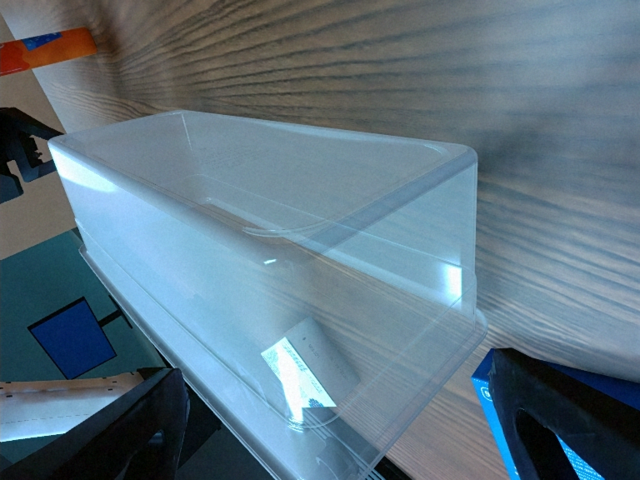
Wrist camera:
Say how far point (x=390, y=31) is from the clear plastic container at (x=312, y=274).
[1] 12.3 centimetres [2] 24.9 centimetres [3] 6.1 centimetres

[1]

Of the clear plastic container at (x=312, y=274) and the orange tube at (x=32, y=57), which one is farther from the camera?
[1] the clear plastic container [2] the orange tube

[2]

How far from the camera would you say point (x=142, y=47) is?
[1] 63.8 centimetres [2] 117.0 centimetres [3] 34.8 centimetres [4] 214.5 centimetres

[3]

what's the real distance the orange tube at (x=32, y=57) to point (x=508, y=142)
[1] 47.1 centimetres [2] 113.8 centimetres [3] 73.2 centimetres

[1]

